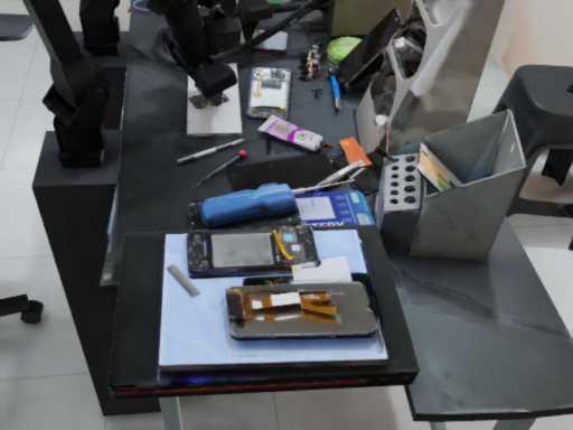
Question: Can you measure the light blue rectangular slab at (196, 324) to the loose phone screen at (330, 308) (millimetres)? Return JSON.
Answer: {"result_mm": 157}

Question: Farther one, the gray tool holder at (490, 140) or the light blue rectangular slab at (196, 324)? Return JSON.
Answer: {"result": "gray tool holder"}

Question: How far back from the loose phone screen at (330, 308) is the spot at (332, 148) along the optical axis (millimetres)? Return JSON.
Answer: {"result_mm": 340}

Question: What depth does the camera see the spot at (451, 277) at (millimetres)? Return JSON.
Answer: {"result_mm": 878}

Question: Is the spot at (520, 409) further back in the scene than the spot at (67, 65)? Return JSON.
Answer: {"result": false}

